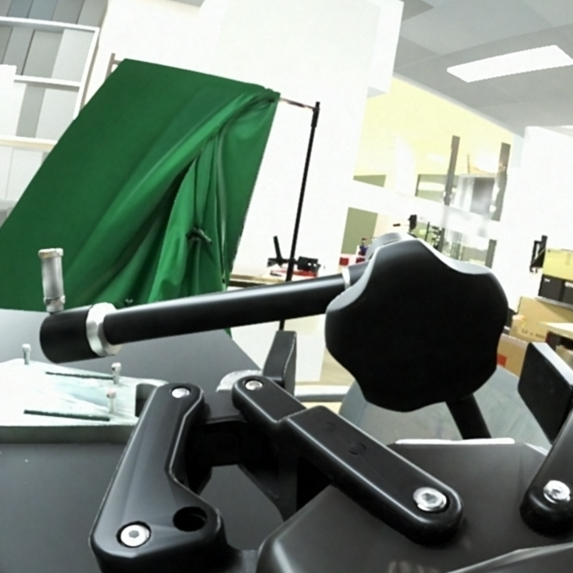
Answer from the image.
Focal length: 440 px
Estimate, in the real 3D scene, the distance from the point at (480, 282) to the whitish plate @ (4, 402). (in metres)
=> Roughly 0.466 metres
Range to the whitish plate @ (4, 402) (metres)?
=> Roughly 0.400 metres
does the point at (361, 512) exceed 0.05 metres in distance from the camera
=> Yes
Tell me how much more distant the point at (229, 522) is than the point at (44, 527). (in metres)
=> Roughly 0.057 metres
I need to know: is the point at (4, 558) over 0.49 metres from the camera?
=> No
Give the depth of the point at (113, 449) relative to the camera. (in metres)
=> Roughly 0.403 metres
